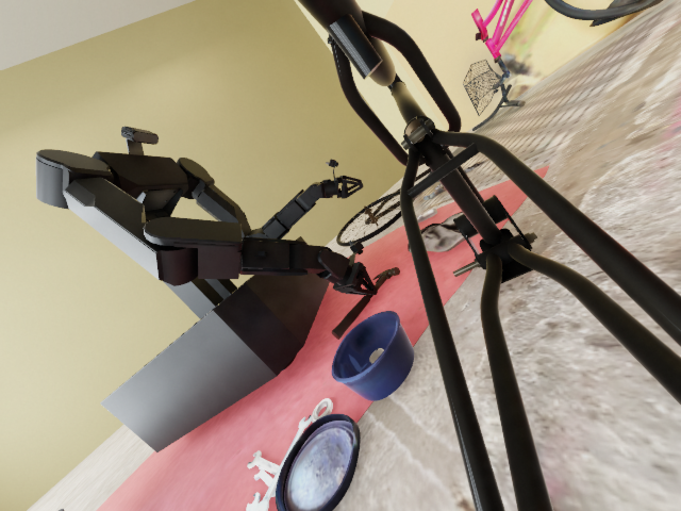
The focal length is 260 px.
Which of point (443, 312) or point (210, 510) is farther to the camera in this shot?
point (210, 510)

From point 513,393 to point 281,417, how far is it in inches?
17.67

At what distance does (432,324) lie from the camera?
8.06 inches

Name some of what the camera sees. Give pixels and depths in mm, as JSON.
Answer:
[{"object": "black spoked wheel", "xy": [348, 224], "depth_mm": 1775}, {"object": "tyre", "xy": [576, 14], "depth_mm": 1303}, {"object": "blue tub", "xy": [366, 333], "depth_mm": 482}, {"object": "shallow round disc", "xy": [312, 465], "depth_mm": 353}, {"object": "bicycle", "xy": [491, 43], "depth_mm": 1660}]

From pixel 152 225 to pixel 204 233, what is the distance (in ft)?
0.288

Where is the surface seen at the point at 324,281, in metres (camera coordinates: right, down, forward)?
(-0.062, 0.098, 0.966)

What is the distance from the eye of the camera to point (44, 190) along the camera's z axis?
571 mm

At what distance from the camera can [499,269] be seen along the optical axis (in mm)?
379

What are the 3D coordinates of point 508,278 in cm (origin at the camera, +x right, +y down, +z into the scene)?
(24.5, 3.4, 37.8)

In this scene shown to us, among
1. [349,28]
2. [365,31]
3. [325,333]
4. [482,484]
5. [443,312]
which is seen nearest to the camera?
[482,484]

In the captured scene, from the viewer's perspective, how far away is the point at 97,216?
20.27 inches

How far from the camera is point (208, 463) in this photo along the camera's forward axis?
1.883 feet

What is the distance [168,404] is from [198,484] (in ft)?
0.719

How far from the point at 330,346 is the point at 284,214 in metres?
0.582

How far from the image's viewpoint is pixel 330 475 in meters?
0.324

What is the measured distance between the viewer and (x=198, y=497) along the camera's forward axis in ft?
1.606

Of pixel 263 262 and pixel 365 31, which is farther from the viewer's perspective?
pixel 263 262

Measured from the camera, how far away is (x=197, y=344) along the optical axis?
59.1cm
